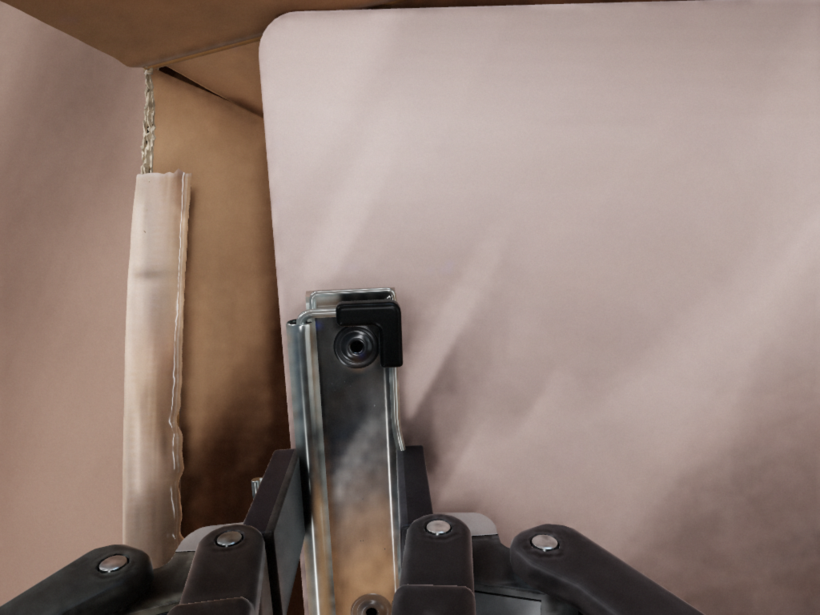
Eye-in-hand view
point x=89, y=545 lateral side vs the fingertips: left
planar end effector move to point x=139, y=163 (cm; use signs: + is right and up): (-16, 8)
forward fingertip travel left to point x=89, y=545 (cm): 25
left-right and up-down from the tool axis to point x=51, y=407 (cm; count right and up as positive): (-24, -9)
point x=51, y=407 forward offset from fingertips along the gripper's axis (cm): 29
